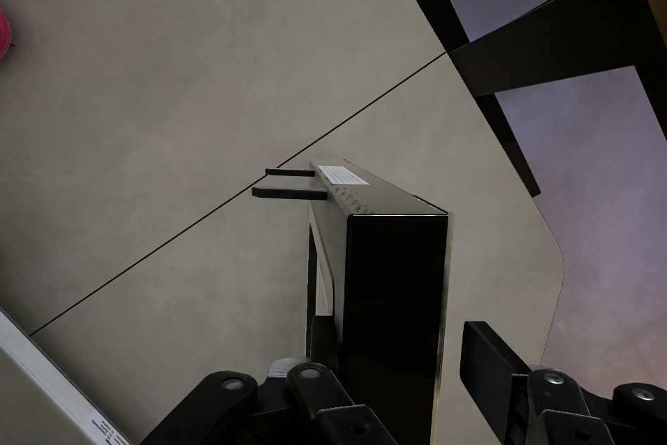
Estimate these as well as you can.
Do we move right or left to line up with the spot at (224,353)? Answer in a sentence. Compared with the jaws, the spot at (224,353) is off to the left.
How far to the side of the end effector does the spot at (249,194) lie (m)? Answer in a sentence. The off-center distance of the spot at (249,194) from the gripper centerline is 0.085m to the left.
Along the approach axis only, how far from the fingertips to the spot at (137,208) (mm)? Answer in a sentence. Looking down the gripper's axis, the fingertips are behind the spot at (137,208) by 267mm.
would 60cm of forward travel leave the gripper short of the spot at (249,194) No
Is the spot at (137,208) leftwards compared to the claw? Yes
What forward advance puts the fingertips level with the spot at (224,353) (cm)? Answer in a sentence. Measured along the approach axis, the fingertips are short of the spot at (224,353) by 26.7cm.
